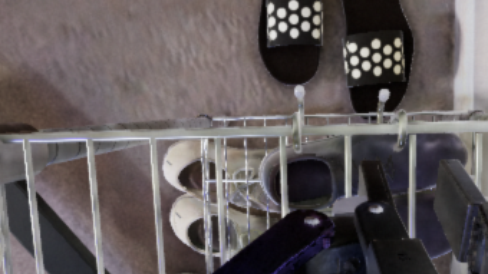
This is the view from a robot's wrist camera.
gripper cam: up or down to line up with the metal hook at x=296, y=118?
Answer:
That's a move up.
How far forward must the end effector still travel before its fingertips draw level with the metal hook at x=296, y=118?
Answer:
The metal hook at x=296, y=118: 3.7 cm.
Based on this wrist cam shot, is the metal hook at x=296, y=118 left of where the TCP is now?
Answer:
Yep.
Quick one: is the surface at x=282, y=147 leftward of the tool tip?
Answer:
Yep.
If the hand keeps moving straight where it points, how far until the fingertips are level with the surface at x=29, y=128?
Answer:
About 6.3 cm.
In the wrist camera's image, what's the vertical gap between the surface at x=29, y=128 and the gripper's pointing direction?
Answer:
Looks like 0.2 cm up.
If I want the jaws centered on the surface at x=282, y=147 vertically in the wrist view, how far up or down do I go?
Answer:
Just 0.3 cm up.
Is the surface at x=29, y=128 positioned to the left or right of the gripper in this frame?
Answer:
For the surface at x=29, y=128, it's left.
